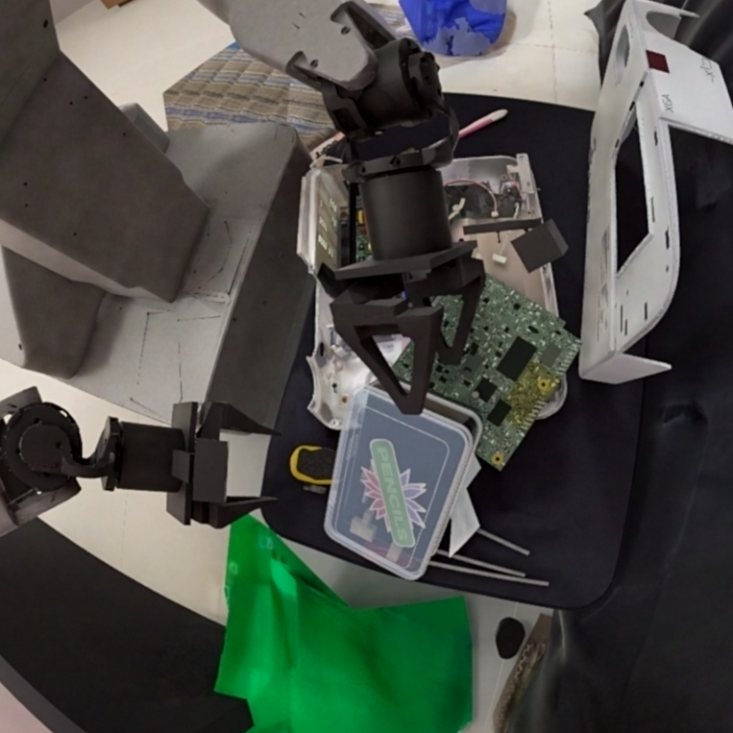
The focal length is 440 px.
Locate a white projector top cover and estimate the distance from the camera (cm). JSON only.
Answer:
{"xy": [690, 79], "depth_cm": 20.7}

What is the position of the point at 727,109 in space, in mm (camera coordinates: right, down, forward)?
(247, -183, 196)

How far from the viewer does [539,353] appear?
37.7cm

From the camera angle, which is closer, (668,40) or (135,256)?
(668,40)

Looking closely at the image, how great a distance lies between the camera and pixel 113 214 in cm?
45.4

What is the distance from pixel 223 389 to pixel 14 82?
1.522ft

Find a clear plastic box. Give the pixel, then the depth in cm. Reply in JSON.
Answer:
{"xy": [388, 511], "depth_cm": 36.3}

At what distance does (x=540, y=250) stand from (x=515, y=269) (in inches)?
7.10

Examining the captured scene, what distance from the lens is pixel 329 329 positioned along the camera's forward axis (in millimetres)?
500

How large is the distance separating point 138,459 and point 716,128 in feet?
1.582

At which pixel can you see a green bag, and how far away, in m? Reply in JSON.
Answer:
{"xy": [324, 694], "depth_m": 0.535}

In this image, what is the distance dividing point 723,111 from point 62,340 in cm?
82.9

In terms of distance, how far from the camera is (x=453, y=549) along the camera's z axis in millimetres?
412

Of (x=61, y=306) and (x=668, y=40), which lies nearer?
(x=668, y=40)

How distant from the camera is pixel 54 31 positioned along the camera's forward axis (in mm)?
264

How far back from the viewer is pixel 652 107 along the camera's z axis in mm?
216

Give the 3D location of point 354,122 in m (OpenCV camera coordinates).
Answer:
(-0.010, -0.164, 0.266)

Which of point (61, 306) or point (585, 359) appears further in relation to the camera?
point (61, 306)

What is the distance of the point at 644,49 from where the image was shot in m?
0.221

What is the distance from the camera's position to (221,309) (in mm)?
580
